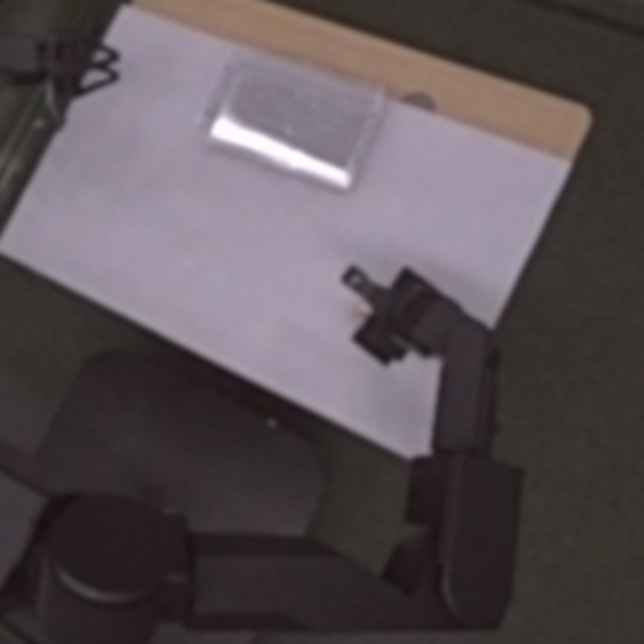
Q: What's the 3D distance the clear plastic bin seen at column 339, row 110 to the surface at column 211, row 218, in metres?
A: 0.27
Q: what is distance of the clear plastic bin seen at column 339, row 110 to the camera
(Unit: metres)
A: 1.22
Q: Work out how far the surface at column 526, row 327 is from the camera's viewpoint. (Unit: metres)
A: 1.80
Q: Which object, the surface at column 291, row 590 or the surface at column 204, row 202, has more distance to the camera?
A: surface at column 204, row 202
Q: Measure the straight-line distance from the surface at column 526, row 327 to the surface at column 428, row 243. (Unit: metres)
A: 0.71
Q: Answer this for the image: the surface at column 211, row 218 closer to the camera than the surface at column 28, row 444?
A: Yes.
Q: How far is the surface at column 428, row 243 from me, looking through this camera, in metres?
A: 1.17
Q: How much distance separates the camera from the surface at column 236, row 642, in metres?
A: 1.47
